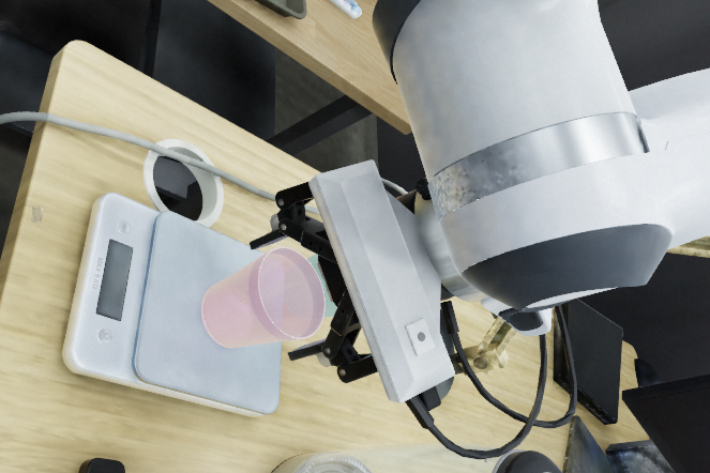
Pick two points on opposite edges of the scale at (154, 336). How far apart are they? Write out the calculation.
Actual size ≈ 15.2 cm
Edges: (163, 394), (205, 225)
Size in pixels = √((205 − 163)² + (394 − 225)²) = 174 px
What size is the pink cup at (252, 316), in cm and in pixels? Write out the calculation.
Actual size ≈ 10.3 cm
Edges: (213, 340), (319, 276)
Size in pixels = √((319 − 213)² + (340 − 276)²) = 124 px
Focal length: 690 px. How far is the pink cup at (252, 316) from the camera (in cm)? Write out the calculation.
Distance from the camera = focal length × actual size / size in pixels = 690 × 10.3 / 124 = 57.3 cm
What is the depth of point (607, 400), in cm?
111.2
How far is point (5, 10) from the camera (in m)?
1.345
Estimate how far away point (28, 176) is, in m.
0.549
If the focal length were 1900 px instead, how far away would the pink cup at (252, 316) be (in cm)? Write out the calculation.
Distance from the camera = focal length × actual size / size in pixels = 1900 × 10.3 / 124 = 157.8 cm
